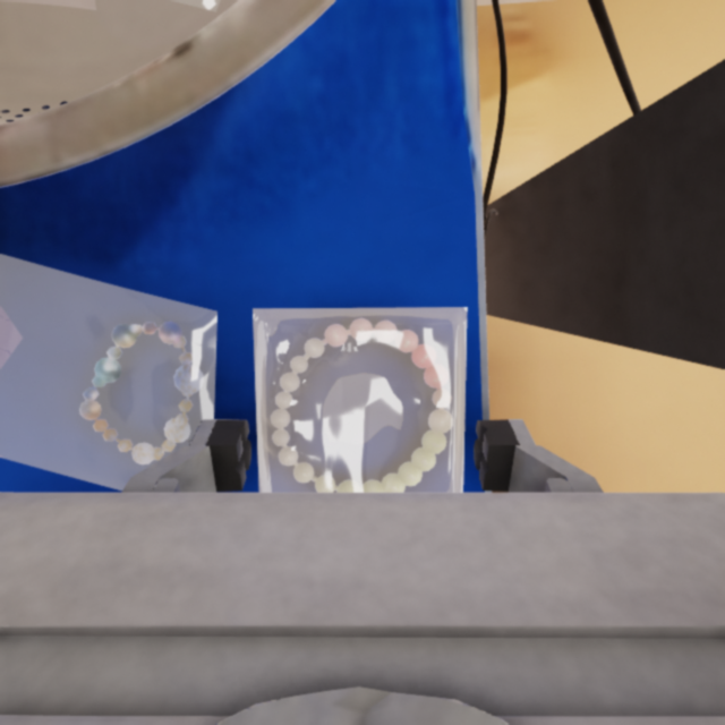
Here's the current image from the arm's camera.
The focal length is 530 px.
What's the z-distance of pixel (x=476, y=627) from the camera? In inches, please. -> roughly 3.8 inches
I'm trying to figure out if pixel (x=279, y=68) or pixel (x=486, y=655) is closer to the camera. Which? -> pixel (x=486, y=655)
Determine the additional camera distance of pixel (x=585, y=286) over pixel (x=660, y=133). In inches, please. -> roughly 4.5 inches
